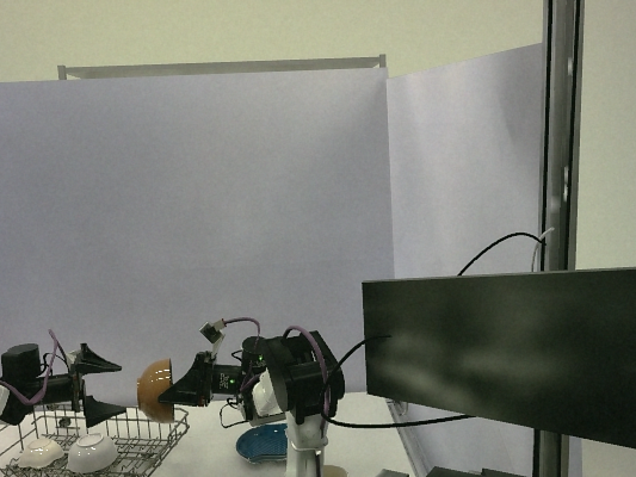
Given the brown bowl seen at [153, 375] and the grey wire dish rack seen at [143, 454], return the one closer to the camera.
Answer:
brown bowl
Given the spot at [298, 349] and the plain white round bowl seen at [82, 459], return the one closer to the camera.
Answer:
spot at [298, 349]
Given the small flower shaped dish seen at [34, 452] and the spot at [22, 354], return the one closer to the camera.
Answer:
spot at [22, 354]
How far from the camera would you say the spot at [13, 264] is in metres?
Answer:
1.65
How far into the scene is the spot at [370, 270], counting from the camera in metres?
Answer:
1.71
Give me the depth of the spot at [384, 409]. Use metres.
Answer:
1.64
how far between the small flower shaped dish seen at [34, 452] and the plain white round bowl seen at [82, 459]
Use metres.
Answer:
0.13
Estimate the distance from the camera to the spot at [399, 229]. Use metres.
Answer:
1.60
